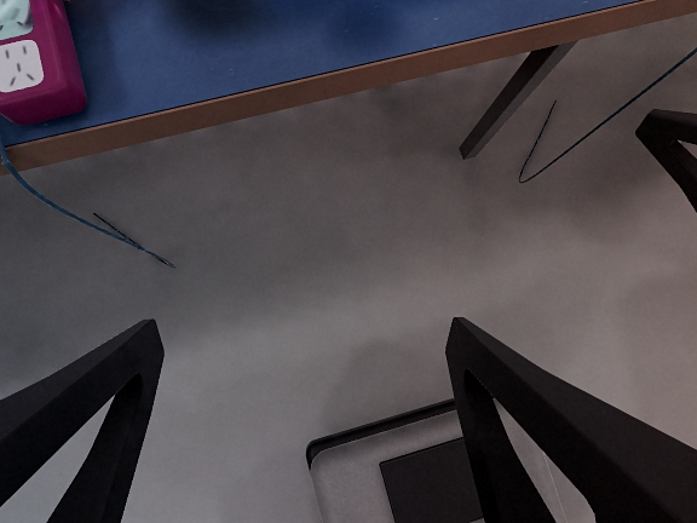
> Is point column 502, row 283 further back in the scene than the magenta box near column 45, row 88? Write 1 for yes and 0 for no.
1
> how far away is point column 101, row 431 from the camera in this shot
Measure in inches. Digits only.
3.7
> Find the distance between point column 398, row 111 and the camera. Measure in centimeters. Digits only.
115.5
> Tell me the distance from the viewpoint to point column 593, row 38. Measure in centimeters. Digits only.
124.5
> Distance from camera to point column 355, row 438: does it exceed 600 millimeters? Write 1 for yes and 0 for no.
1
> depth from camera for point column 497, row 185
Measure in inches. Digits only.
44.7
